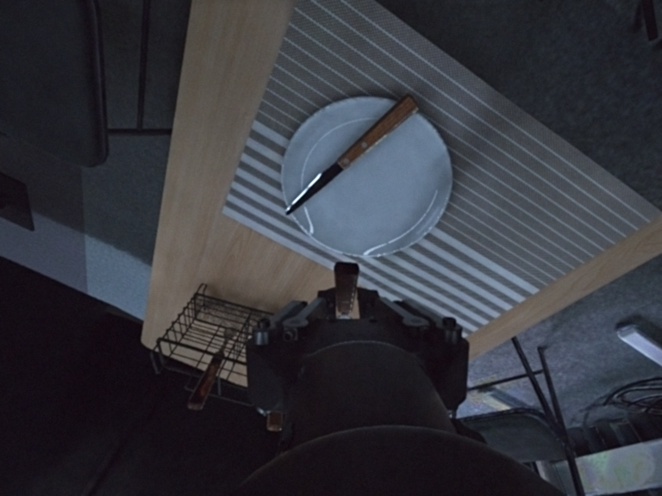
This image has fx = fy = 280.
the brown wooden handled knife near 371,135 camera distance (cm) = 29
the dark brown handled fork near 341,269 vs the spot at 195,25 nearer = dark brown handled fork near 341,269
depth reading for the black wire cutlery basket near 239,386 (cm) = 47
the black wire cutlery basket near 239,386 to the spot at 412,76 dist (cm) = 50
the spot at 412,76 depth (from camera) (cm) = 28
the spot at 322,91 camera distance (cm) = 30
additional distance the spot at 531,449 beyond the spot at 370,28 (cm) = 76
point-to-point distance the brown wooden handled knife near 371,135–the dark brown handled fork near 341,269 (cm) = 17
